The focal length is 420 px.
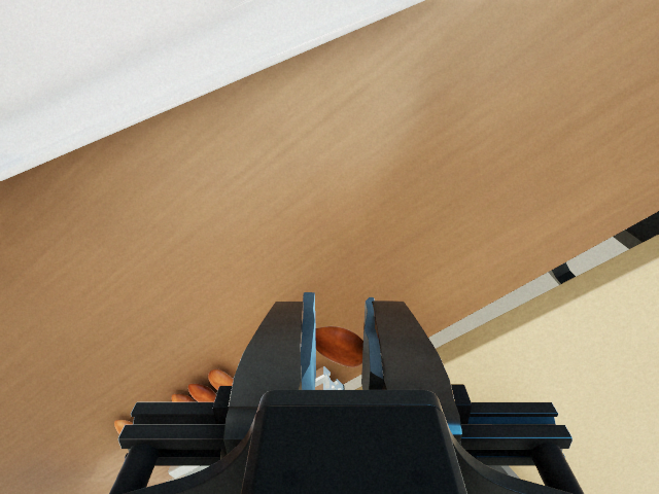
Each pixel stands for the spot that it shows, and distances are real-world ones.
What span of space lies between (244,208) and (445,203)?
95 mm

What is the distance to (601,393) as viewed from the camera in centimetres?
31.0

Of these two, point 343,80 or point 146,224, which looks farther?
point 146,224

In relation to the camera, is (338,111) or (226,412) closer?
(226,412)

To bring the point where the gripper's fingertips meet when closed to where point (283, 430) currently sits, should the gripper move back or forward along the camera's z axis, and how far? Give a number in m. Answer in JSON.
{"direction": "back", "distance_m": 0.075}

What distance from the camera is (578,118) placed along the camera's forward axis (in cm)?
17.9

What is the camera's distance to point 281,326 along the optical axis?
11.2 cm

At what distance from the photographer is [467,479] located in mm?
70

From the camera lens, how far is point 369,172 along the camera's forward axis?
0.19 meters

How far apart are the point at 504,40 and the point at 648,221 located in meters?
0.23

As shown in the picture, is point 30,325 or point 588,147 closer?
point 588,147

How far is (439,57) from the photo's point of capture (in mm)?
168

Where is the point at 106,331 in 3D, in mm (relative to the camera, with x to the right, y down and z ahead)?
(-125, 48, 235)

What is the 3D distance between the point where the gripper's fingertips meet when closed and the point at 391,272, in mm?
89

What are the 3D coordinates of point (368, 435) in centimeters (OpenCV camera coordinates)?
(0.5, 2.6, 5.7)

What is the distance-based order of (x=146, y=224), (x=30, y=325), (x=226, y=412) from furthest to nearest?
(x=30, y=325)
(x=146, y=224)
(x=226, y=412)

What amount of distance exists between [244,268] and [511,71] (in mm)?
151

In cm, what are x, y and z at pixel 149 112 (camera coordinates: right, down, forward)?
(-5.9, -4.4, 13.7)

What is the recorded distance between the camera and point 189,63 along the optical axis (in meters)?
0.15

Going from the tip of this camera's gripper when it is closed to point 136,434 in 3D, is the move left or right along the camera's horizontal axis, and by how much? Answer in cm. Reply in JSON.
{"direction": "left", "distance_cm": 4.6}

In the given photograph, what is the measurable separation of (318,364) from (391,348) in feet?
0.50

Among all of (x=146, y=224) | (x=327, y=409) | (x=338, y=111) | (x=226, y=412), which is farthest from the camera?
(x=146, y=224)

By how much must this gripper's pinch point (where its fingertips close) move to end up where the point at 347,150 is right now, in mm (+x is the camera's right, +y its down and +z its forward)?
(5, -69, 53)

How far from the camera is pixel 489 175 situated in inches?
7.54

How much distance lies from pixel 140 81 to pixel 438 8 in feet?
0.38

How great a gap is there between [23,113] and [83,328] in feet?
0.39

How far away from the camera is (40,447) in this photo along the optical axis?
0.28 metres
